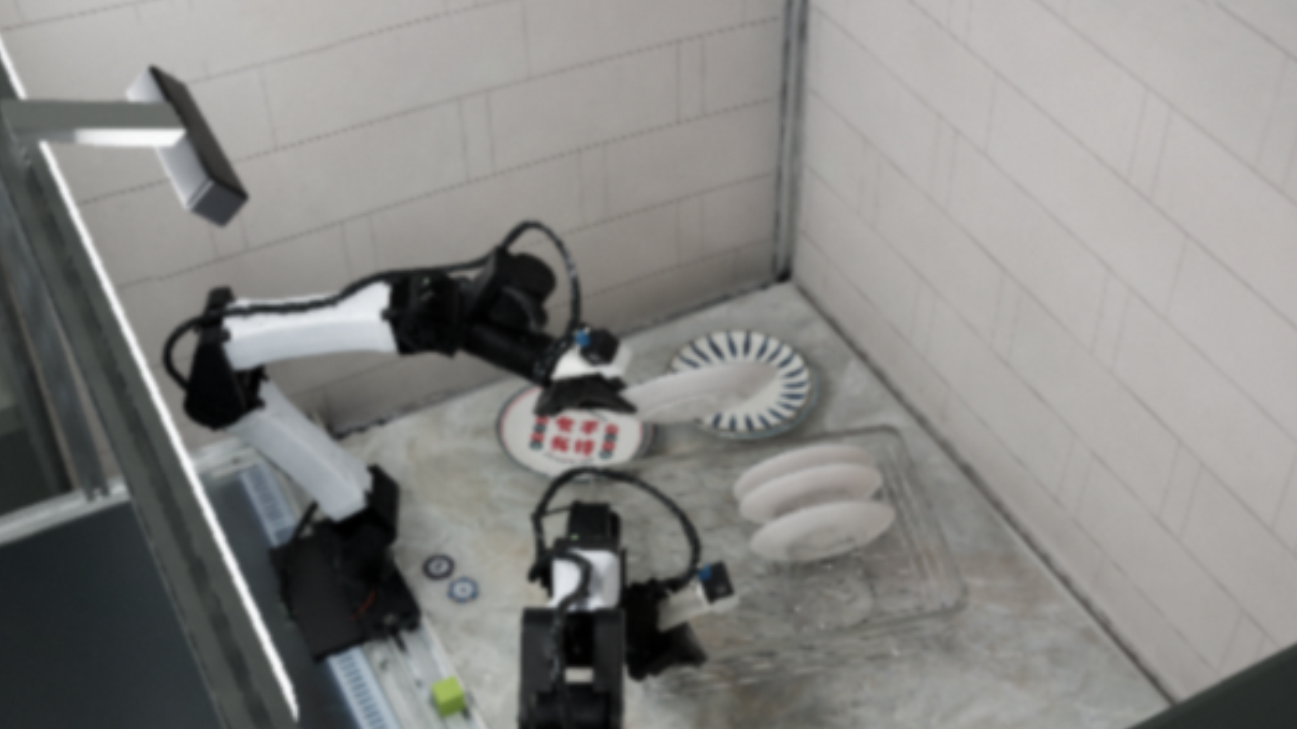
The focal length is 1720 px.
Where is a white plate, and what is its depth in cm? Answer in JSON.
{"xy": [655, 397], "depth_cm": 189.3}
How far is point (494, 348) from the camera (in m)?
1.850
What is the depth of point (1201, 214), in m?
1.735
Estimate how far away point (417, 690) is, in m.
2.015
